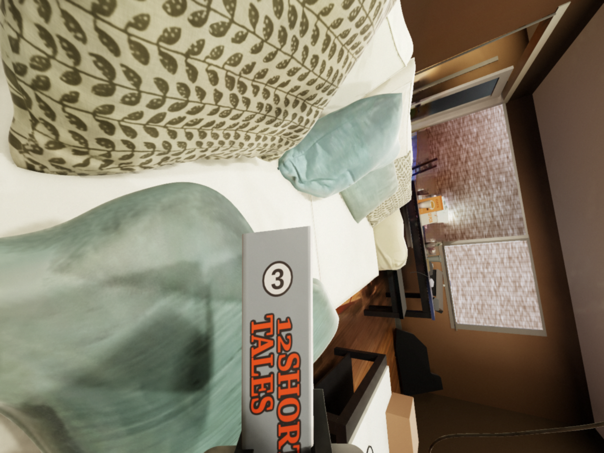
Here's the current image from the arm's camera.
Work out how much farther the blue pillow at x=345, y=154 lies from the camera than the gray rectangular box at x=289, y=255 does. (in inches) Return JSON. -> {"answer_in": 23.0}
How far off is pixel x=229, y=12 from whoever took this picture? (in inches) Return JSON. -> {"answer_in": 7.6}
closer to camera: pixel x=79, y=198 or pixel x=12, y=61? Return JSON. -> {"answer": "pixel x=12, y=61"}
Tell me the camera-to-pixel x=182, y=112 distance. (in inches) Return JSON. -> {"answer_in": 9.9}
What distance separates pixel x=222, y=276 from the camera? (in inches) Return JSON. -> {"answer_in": 8.4}
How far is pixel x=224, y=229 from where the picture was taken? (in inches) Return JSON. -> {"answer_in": 8.9}
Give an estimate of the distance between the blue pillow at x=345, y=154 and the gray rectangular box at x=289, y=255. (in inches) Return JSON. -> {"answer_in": 25.3}
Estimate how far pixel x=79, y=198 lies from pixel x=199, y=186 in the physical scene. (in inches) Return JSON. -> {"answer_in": 7.3}
